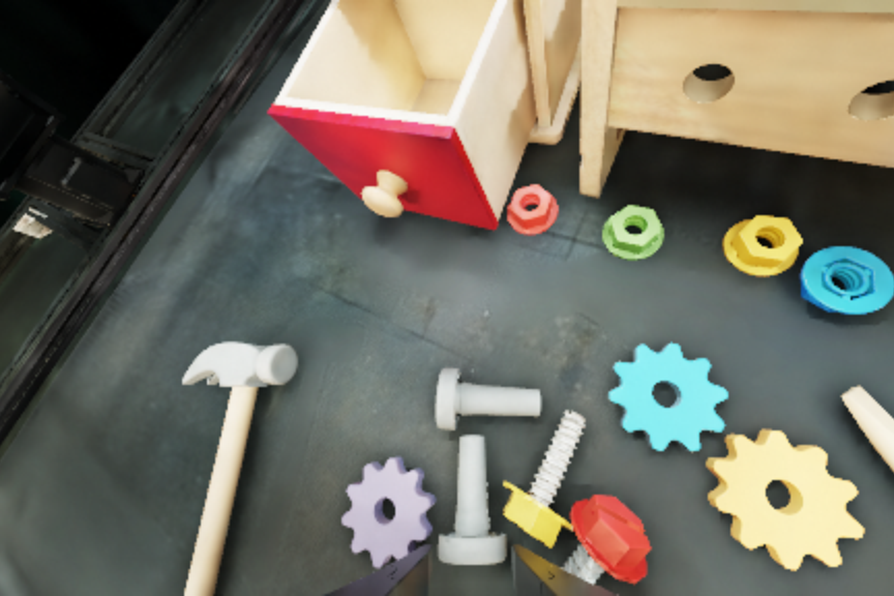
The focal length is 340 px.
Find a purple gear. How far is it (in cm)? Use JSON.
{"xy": [377, 541], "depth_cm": 18.5}
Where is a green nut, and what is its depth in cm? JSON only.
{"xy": [650, 234], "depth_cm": 19.5}
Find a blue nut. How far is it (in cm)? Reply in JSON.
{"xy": [863, 270], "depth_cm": 16.6}
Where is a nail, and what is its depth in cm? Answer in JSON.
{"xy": [470, 528], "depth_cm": 16.2}
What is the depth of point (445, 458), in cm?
19.9
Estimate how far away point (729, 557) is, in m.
0.154
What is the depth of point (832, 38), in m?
0.107
